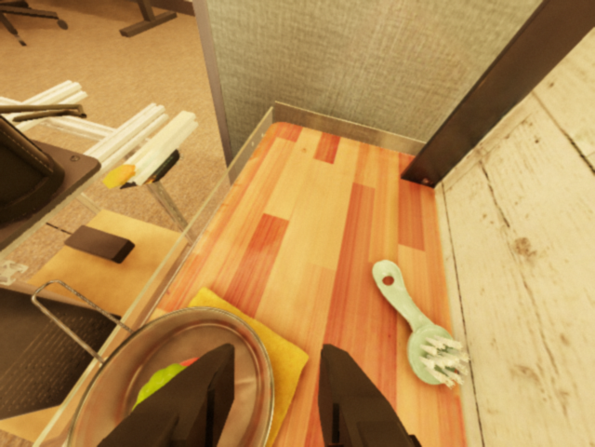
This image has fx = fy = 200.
<question>Forward distance along the tool axis, fingertips to the brush near (x=430, y=366)? Give it in millimetres. Tell me briefly.</question>
<answer>I'd say 52 millimeters.</answer>
<question>Estimate the left/right move needed to align the gripper with the brush near (x=430, y=366). Give it in millimetres. Tell me briefly.</question>
<answer>101 millimeters right, approximately.</answer>
<question>Relative to the gripper, where exactly is the point at (x=261, y=78): left/right, above/below, ahead/behind? Give it in millimetres. Tell me briefly.</question>
<answer>43 millimeters left, 290 millimeters up and 198 millimeters forward.</answer>
<question>What is the forward (approach-axis) distance from the jaw tips to the point at (x=59, y=155)? Give it in millimetres. Tell me briefly.</question>
<answer>About 129 millimeters.</answer>
<question>wrist view, fingers at the point at (x=271, y=445), up or down? Answer in a sentence.</question>
<answer>It has to go down to point at the point at (x=271, y=445).</answer>
